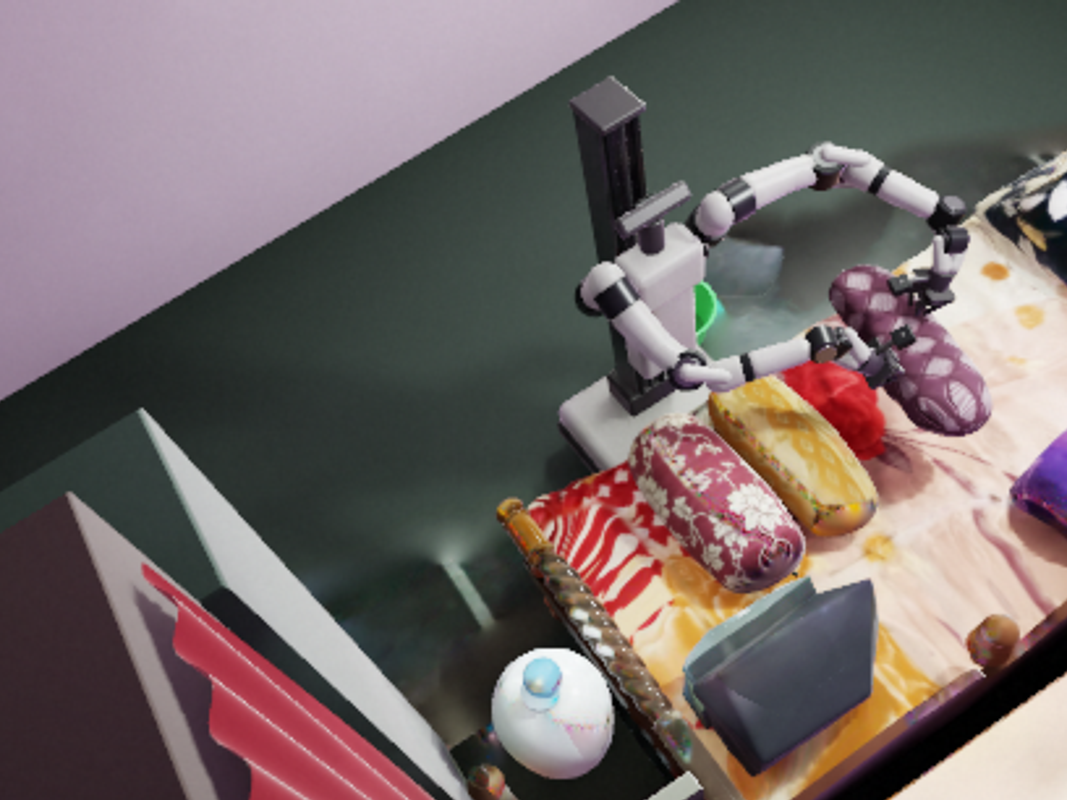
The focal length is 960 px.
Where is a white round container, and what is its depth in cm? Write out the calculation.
Pixel: (532, 696)
Edges: (551, 648), (551, 778)
Span in the image = 778 - 648 = 130 px
Real span ~ 28.6 cm
Depth = focal length * real span / span in the image = 960 * 28.6 / 130 = 211.2 cm
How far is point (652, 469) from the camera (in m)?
2.28
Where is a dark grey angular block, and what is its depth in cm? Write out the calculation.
Pixel: (804, 670)
Edges: (703, 724), (875, 604)
Span in the image = sqrt((875 - 703)**2 + (724 - 604)**2) = 210 px
Real span ~ 42.9 cm
Depth = focal length * real span / span in the image = 960 * 42.9 / 210 = 196.1 cm
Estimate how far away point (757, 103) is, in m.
3.65
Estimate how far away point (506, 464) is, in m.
3.09
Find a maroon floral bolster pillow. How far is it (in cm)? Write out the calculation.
Pixel: (686, 482)
Edges: (640, 431), (786, 577)
Span in the image = sqrt((786 - 640)**2 + (577 - 431)**2) = 206 px
Real span ~ 48.0 cm
Depth = focal length * real span / span in the image = 960 * 48.0 / 206 = 223.7 cm
